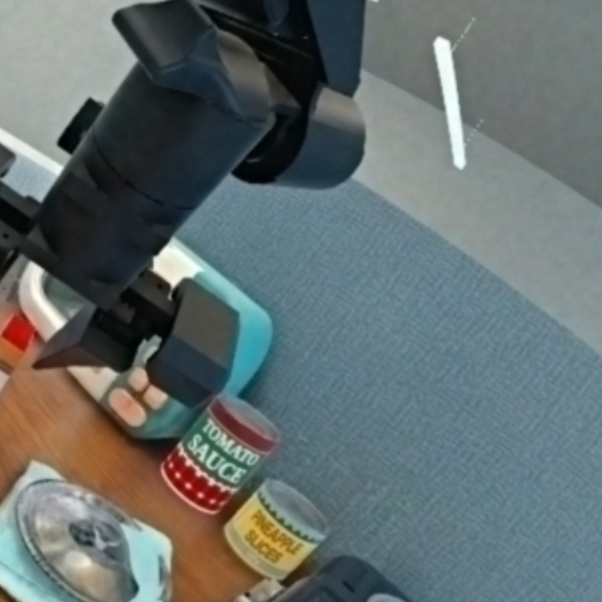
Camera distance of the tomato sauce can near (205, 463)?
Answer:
0.442 meters
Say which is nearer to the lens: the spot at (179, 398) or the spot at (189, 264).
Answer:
The spot at (179, 398)
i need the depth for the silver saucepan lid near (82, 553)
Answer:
0.261 meters
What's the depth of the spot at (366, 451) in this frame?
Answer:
0.525 meters
